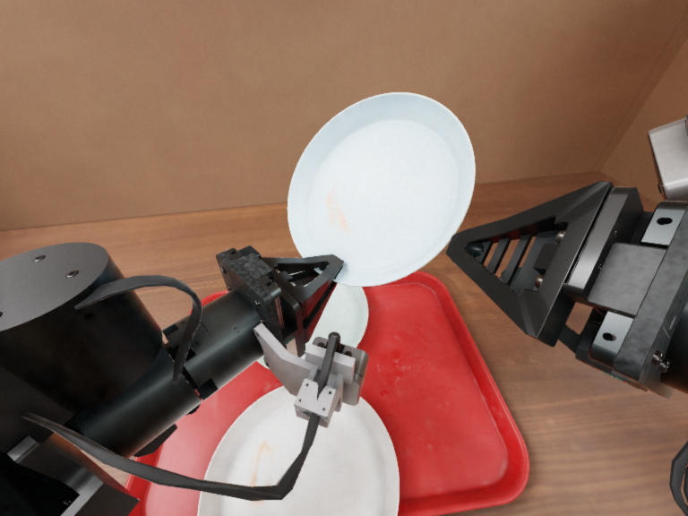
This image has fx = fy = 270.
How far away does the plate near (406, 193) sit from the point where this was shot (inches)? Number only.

9.9

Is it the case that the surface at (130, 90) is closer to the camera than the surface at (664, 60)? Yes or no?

Yes

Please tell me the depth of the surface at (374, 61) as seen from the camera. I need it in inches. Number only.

19.9

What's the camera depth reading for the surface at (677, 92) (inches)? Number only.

22.3

